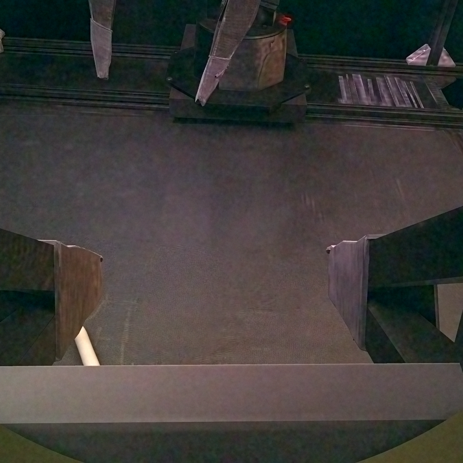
Using the camera on my hand, how far up or down is the spot at pixel (x=156, y=286) from where I point? (Unit: inches)
down 5.1 inches

Work out how far left or right the spot at pixel (x=156, y=286) is from the claw. (Unit: inches)
left 2.6 inches

Still short of the spot at pixel (x=156, y=286) after the jaws advance 23 inches straight ahead?
no

Looking at this frame, should the TCP go left to align with the spot at pixel (x=118, y=244)?
yes

how far is the spot at pixel (x=118, y=244) in front of gripper along the direction its pointing
(Unit: inches)
14.9 inches

